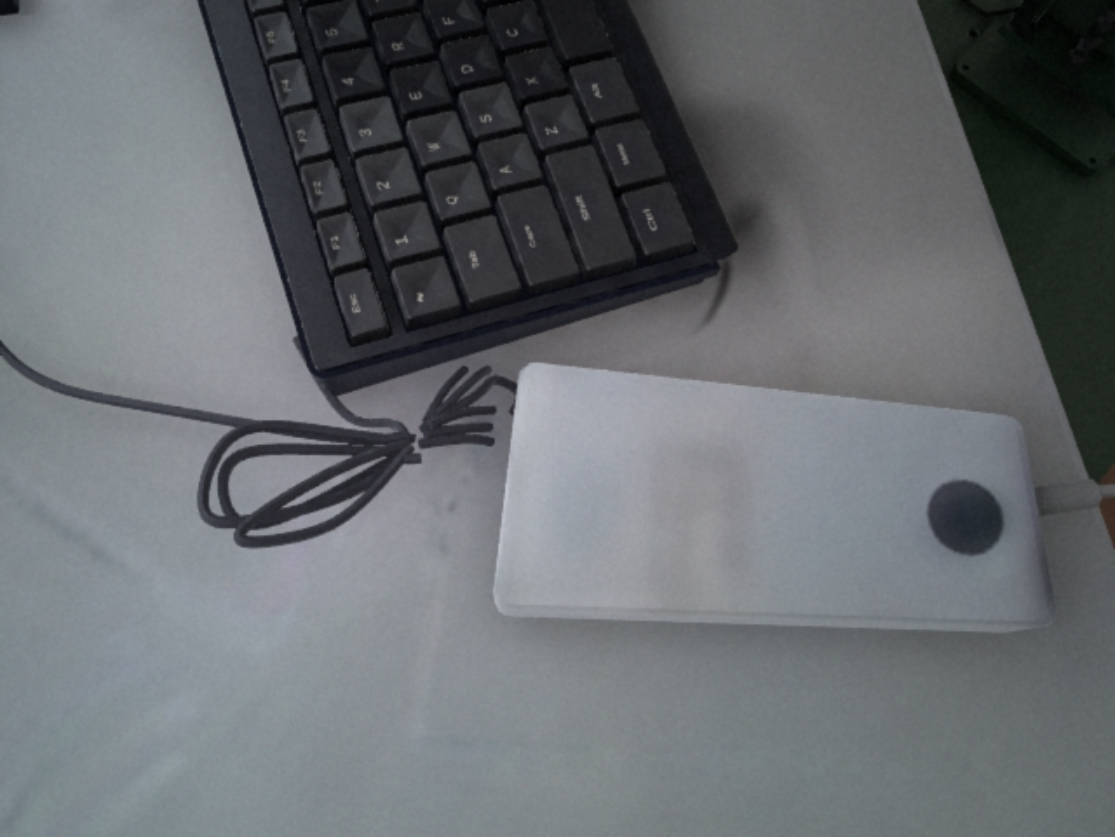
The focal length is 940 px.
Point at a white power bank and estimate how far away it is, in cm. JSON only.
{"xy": [610, 461], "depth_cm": 26.1}
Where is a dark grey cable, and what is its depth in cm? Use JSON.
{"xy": [250, 426], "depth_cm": 24.2}
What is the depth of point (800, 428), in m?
0.266
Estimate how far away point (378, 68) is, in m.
0.298
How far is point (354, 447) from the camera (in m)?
0.251
